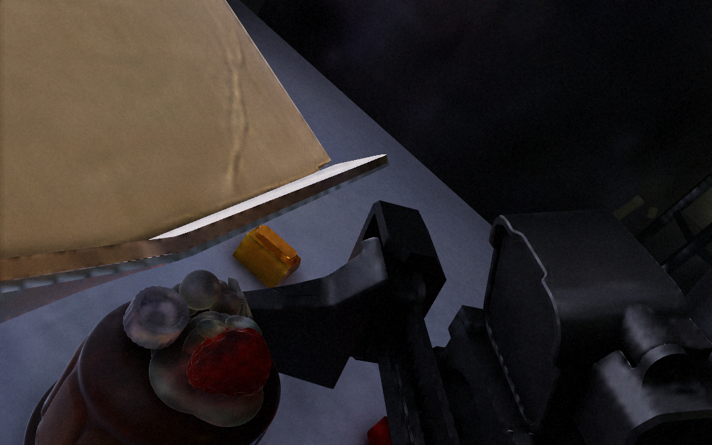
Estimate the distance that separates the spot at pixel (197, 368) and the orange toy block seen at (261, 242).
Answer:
17.8 centimetres.
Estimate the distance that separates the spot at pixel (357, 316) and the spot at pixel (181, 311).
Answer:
7.3 centimetres.
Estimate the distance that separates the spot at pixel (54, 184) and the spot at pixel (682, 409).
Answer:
12.0 centimetres.
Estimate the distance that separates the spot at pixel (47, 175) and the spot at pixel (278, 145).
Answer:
5.9 centimetres.
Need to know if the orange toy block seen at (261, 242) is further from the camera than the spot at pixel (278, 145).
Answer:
Yes.
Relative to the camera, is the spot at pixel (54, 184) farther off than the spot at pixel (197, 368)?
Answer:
No.
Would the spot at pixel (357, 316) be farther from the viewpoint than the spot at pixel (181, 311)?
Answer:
Yes.
